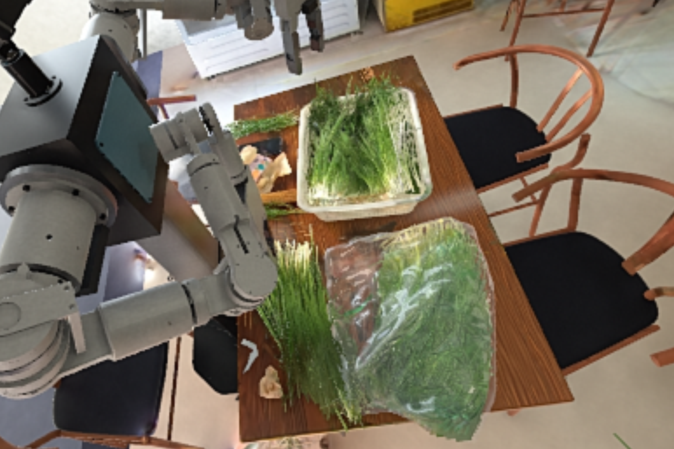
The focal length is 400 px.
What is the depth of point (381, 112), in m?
1.17
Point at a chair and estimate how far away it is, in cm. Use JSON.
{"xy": [577, 271], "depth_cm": 120.4}
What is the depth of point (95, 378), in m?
1.44
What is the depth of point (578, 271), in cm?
120.3
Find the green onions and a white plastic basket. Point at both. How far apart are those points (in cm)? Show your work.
Green onions: pixel (341, 166), depth ~ 114.5 cm
White plastic basket: pixel (426, 187), depth ~ 101.6 cm
Offset in the image plane ~ 20.9 cm
Depth offset = 114.5 - 101.6 = 12.9 cm
Straight-line distance = sqrt(offset in the image plane**2 + depth offset**2) = sqrt(20.9**2 + 12.9**2) = 24.6 cm
